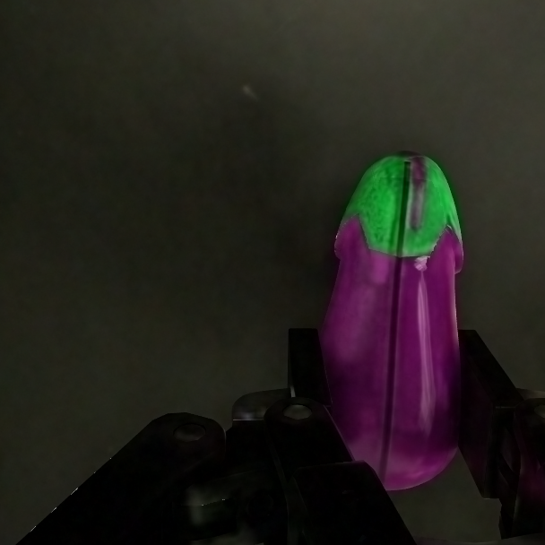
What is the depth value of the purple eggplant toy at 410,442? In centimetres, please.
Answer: About 14.8 cm
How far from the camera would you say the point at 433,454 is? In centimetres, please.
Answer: About 15.1 cm
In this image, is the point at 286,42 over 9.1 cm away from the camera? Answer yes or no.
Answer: Yes
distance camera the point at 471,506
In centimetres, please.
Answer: About 22.7 cm
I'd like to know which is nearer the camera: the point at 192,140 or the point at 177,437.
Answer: The point at 177,437
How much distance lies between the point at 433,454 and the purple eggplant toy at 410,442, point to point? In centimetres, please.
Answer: About 0.7 cm
